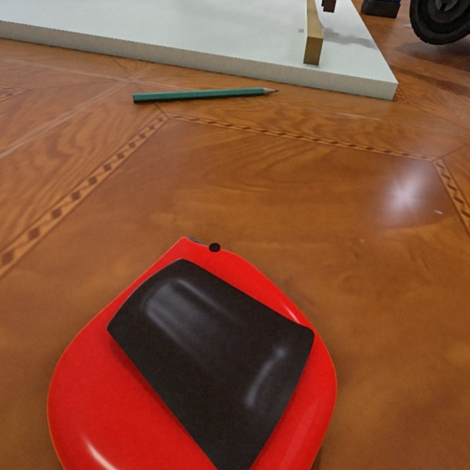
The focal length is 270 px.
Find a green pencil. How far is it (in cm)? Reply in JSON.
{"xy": [168, 96], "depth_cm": 27.1}
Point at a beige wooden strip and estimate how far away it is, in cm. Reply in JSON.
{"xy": [310, 50], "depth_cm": 34.4}
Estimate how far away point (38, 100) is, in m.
0.247
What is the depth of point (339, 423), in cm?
9.6
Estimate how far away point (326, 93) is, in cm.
34.5
